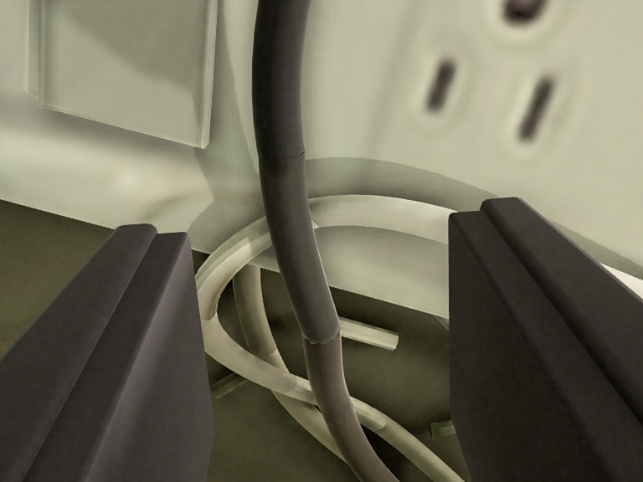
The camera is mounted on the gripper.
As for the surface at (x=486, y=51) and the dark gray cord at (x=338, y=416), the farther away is the dark gray cord at (x=338, y=416).
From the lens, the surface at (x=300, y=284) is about 4.3 inches away.
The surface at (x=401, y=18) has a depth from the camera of 4.1 inches.
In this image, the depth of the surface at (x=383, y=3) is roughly 4.0 inches.
